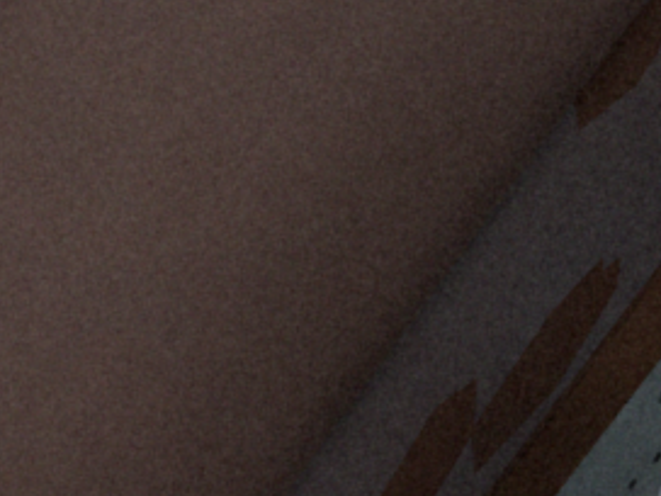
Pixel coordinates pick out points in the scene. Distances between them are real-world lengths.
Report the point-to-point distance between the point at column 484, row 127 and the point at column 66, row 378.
4.3 inches
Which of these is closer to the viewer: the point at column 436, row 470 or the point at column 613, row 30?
the point at column 436, row 470
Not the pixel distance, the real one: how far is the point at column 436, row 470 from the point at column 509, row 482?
1.4 inches
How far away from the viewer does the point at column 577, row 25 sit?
14.2 inches
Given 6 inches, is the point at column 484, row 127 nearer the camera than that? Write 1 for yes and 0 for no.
0
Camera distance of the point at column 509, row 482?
10.0 inches
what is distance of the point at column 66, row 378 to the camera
14.8 inches
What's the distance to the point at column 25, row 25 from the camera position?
14.1 inches
